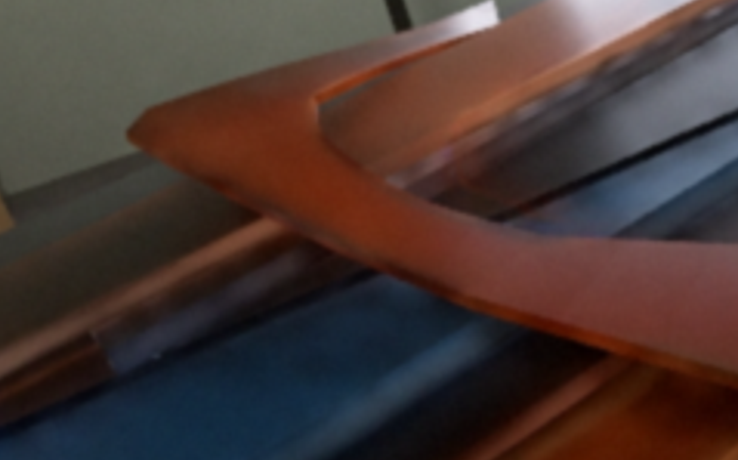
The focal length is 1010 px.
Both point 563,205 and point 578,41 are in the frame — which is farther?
point 578,41

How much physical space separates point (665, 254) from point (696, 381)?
0.023 metres

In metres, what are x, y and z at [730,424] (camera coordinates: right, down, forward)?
(0.056, 0.030, 0.152)

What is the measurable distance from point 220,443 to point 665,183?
9.8 cm

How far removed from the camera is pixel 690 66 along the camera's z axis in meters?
0.254

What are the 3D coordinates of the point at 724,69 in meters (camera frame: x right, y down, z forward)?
(0.088, -0.040, 0.242)

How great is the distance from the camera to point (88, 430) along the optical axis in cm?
19.5

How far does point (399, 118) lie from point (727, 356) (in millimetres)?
140

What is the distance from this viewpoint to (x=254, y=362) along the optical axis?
195mm

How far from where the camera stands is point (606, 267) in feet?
0.563

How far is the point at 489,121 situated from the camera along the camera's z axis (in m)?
0.250

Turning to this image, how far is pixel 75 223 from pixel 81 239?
11.2cm

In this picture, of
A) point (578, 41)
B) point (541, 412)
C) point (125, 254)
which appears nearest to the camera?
point (541, 412)

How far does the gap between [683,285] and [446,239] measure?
0.048 meters

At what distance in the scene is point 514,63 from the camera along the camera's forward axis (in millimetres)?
277

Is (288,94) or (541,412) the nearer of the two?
(541,412)

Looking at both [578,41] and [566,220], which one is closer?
[566,220]

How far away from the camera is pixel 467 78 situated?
279 millimetres

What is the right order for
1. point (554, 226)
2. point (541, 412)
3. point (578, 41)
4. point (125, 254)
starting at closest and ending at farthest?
point (541, 412), point (554, 226), point (125, 254), point (578, 41)

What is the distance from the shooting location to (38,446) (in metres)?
0.197

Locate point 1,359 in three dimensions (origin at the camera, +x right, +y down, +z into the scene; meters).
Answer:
(-0.070, 0.025, 0.210)

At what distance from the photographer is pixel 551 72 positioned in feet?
0.836

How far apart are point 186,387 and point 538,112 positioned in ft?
0.350
